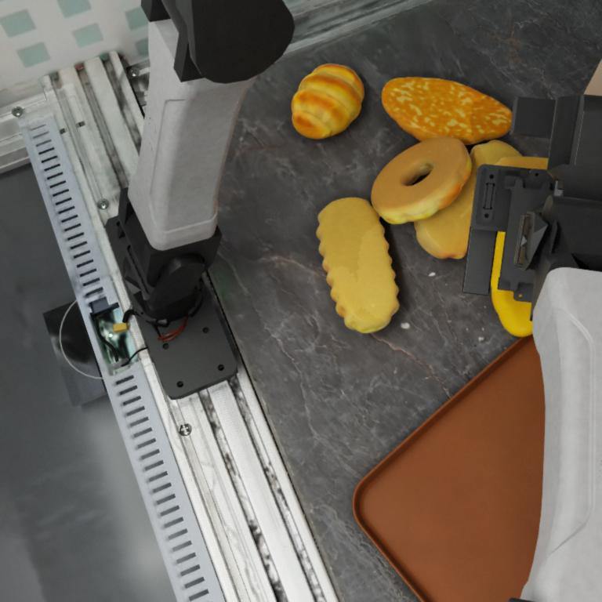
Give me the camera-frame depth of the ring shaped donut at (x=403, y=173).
Depth: 86 centimetres.

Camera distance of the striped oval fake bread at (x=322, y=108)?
The depth is 89 centimetres.

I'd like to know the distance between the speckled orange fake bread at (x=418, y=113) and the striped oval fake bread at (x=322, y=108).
Around 10 centimetres, point to point.

